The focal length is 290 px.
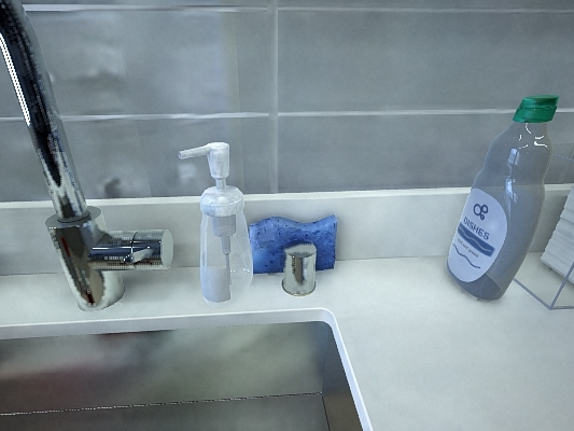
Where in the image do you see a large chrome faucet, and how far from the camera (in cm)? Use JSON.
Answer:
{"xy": [4, 17], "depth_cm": 21.5}

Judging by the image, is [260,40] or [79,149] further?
[79,149]

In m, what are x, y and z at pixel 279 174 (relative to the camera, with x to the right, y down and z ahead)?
(-0.011, -0.054, 0.380)

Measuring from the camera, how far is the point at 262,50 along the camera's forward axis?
31.5 cm

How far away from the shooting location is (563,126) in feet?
1.295

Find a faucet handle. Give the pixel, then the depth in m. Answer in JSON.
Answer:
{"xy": [150, 248], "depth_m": 0.309}

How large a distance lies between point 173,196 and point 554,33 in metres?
0.485

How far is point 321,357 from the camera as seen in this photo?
38.7 cm

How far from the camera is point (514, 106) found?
0.375 m

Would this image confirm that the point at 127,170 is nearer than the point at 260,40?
No

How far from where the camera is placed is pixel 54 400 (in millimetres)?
372

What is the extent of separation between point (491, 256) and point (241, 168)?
30.6 cm

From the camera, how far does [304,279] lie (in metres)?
0.355

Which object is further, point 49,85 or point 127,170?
point 127,170

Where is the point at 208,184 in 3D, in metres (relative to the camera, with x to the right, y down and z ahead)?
(-0.103, -0.040, 0.376)

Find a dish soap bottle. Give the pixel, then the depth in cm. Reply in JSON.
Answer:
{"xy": [504, 246], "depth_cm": 32.3}

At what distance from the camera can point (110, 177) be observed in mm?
357

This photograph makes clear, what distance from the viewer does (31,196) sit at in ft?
1.170

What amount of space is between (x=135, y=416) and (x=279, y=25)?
20.16 inches

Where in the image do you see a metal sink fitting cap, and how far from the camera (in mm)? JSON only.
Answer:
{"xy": [297, 284], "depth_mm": 358}

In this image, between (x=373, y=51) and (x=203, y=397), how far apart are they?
1.598 feet

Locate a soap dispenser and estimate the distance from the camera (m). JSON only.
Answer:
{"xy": [223, 253], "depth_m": 0.313}
